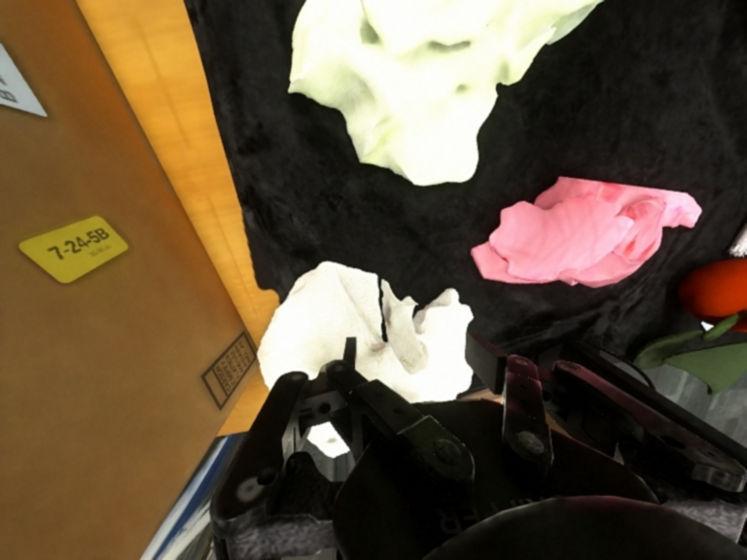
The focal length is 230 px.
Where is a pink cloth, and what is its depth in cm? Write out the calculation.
Location: (631, 223)
Endpoints: (583, 283), (588, 180)
Size in pixels = sqrt((588 - 583)^2 + (283 - 180)^2) = 103 px
Physical size ≈ 11.3 cm
Distance from the camera = focal length * physical size / size in pixels = 230 * 11.3 / 103 = 25.2 cm
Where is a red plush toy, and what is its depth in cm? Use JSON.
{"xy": [720, 313], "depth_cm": 24.6}
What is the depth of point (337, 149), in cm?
22.4
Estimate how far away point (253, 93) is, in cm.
20.1
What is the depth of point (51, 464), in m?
0.106
